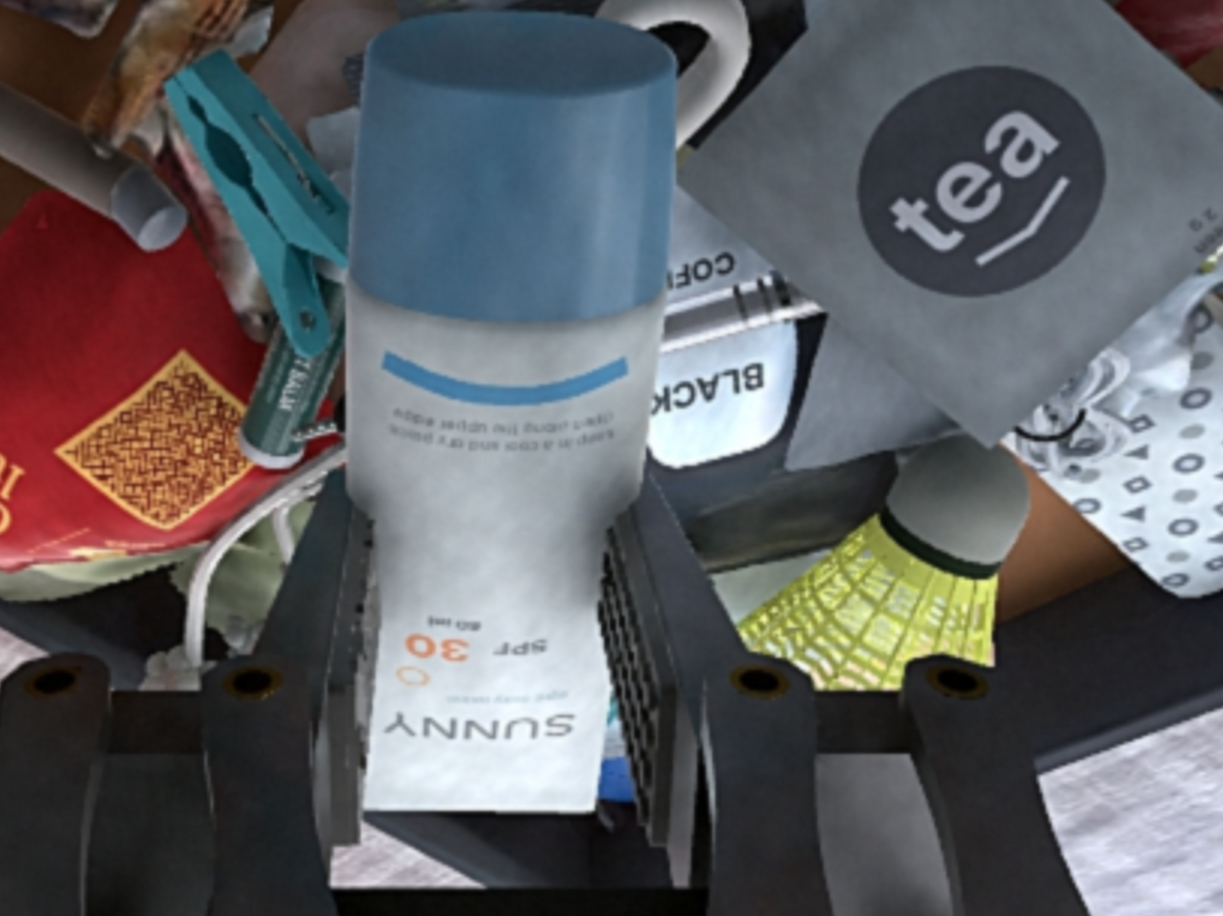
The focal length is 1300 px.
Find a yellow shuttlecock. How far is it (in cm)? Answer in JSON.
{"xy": [951, 482], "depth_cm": 26.0}
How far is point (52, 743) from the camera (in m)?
0.123
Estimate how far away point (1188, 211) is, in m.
0.215
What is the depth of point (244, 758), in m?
0.121
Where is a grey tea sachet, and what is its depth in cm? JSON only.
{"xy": [1032, 247], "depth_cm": 21.9}
